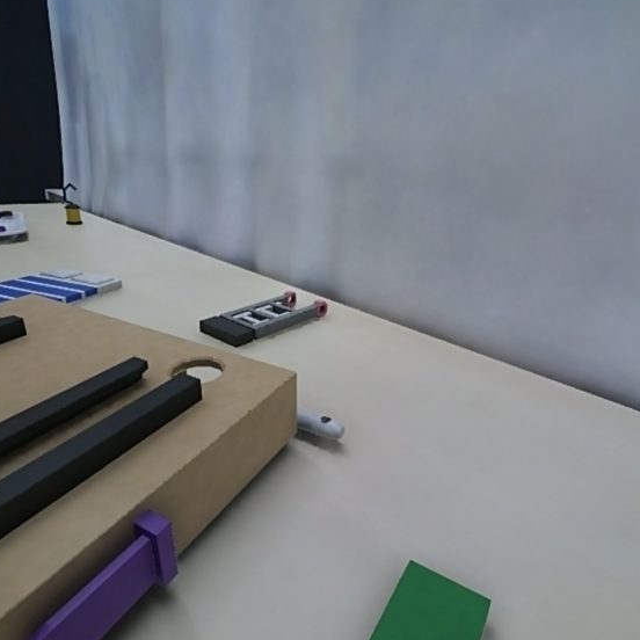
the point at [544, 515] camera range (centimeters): 15.7
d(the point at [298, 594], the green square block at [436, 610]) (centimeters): 3.7
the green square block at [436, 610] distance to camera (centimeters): 11.3
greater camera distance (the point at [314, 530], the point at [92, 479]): point at [314, 530]
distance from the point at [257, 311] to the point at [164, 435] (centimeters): 18.2
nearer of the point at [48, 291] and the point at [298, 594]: point at [298, 594]
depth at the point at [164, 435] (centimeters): 13.6
